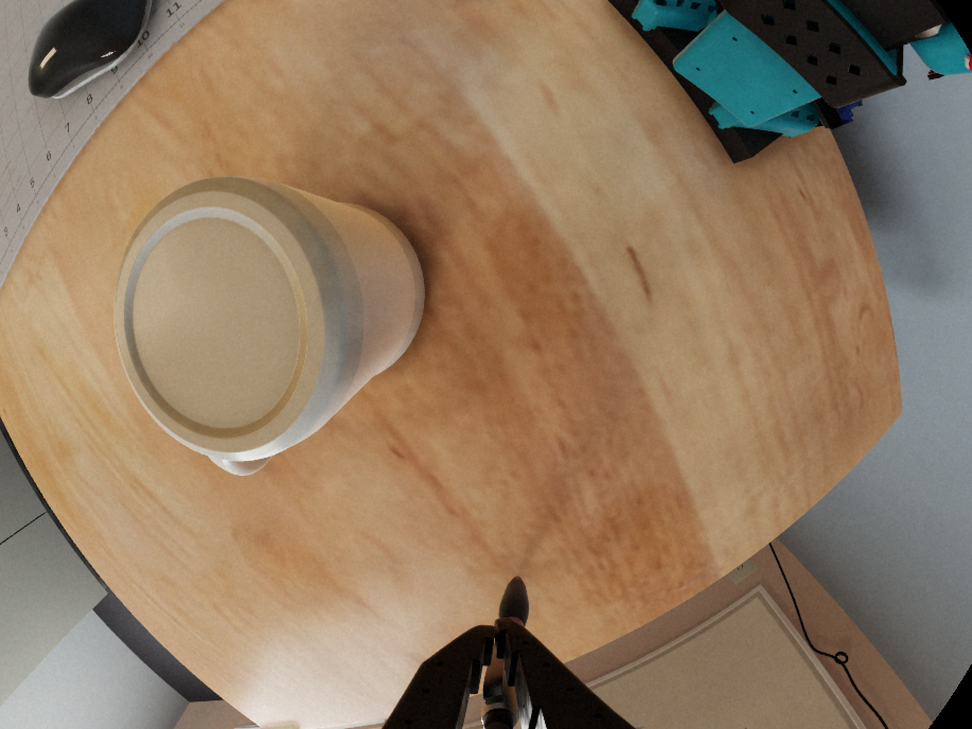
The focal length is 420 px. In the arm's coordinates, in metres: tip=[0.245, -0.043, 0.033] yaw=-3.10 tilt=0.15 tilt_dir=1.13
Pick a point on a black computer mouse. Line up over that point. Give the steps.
Black computer mouse: pixel (90, 46)
Spot straight below the gripper: (453, 476)
Gap right in the image: about -0.202 m
Gap up in the image: about 0.240 m
Image right, in the arm's axes = (cos(yaw), sin(yaw)) = (cos(-3.10), sin(-3.10)) = (-0.999, -0.042)
Image up, in the arm's axes = (-sin(yaw), cos(yaw)) = (0.042, -0.999)
Move = gap right * image right + gap up * image up = -0.202 * (-0.999, -0.042) + 0.240 * (0.042, -0.999) = (0.212, -0.231) m
Target = tip + move = (0.245, -0.043) + (0.212, -0.231) = (0.457, -0.274) m
Distance to move = sqrt(0.212^2 + (-0.231)^2) = 0.314 m
Already lined up (within 0.02 m)? 0.314 >= 0.02, so no
